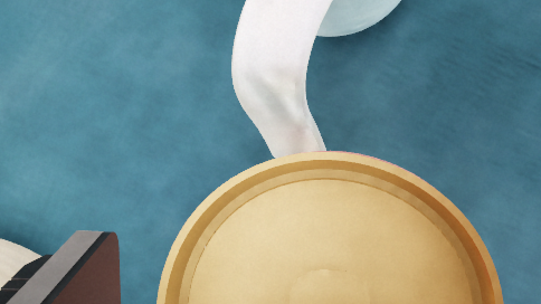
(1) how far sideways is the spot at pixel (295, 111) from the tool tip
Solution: Left by 1.1cm
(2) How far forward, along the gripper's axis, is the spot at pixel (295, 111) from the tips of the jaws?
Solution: Approximately 3.3cm
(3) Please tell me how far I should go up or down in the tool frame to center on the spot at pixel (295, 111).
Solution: Up by 2.7cm
